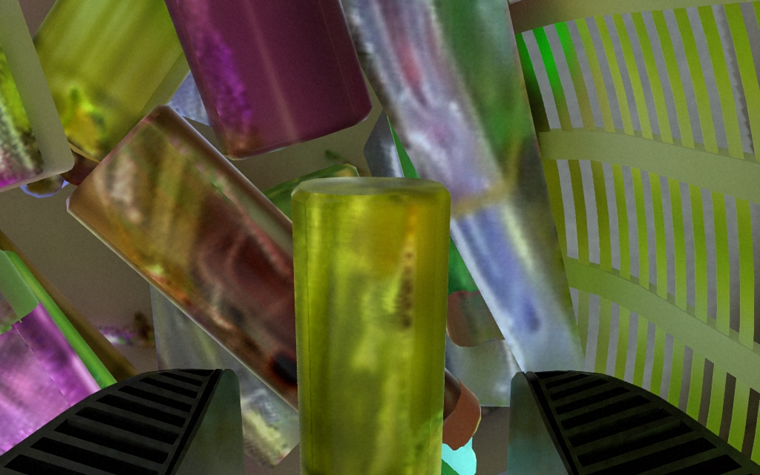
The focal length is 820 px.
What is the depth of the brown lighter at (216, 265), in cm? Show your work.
True size ≈ 2.2 cm
Edges: (179, 308), (272, 202)
Size in the image = √((272 - 179)² + (308 - 202)²) = 141 px
Depth = focal length · true size / size in the image = 820 · 2.2 / 141 = 12.8 cm
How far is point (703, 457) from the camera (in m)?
0.082
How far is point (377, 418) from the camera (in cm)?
11.8
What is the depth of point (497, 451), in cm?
17.0
